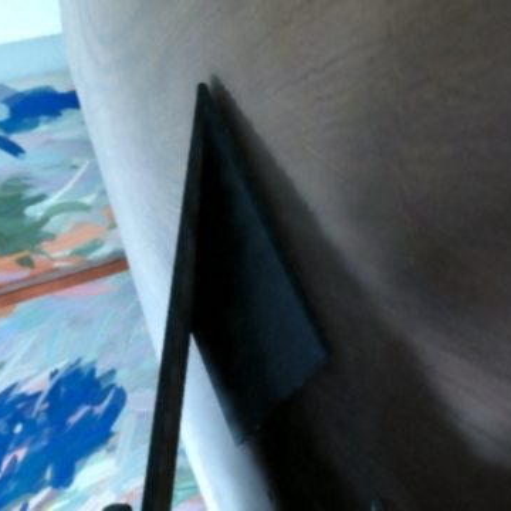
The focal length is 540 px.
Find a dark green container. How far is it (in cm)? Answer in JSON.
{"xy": [276, 322], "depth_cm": 13.8}
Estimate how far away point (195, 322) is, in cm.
28.6
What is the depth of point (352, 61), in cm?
7.4
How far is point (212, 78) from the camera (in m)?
0.139
